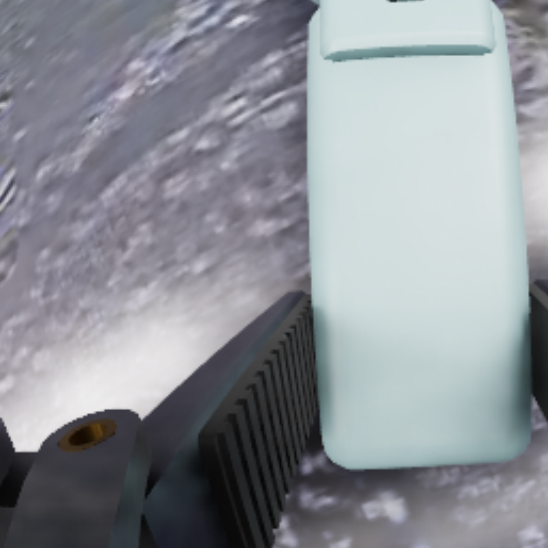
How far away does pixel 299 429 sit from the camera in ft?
0.263

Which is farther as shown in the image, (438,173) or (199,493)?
(438,173)

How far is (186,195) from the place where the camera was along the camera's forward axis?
0.133 m

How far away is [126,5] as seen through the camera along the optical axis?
0.493 ft

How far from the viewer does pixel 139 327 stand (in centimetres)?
13.2

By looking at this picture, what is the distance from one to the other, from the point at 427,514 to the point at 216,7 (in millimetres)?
156

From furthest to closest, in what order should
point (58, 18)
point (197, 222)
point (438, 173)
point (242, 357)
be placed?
point (58, 18)
point (197, 222)
point (438, 173)
point (242, 357)

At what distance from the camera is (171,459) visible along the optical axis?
4.4 cm

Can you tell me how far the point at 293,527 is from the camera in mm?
114

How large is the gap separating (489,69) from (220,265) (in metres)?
0.078

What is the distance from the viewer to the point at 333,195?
0.096 meters

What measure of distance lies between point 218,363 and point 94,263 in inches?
3.32

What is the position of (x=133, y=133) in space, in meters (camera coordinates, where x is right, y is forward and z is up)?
(-0.043, 0.141, 0.042)

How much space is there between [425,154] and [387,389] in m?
0.046

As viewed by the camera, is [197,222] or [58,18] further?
[58,18]

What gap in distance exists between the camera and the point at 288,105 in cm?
12.8

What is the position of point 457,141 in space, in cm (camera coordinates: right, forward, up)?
(3.4, 9.0, 2.7)
